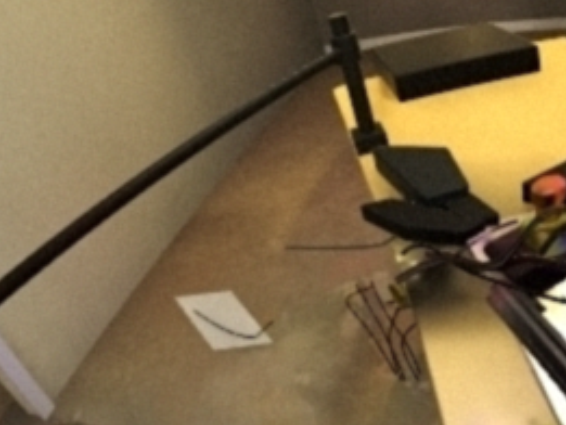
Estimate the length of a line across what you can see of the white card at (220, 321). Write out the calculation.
Actual size ≈ 18.5 cm
Opposite edges: (204, 336), (241, 305)
Size in the image = √((241 − 204)² + (336 − 305)²) = 48 px
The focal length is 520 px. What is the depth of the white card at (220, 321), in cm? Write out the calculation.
Depth = focal length × actual size ÷ size in the image = 520 × 18.5 ÷ 48 = 200.4 cm
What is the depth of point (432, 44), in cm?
118.5
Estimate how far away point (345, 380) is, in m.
1.555
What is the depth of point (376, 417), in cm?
141.6
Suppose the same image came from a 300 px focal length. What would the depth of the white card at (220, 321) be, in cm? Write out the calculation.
Depth = focal length × actual size ÷ size in the image = 300 × 18.5 ÷ 48 = 115.6 cm
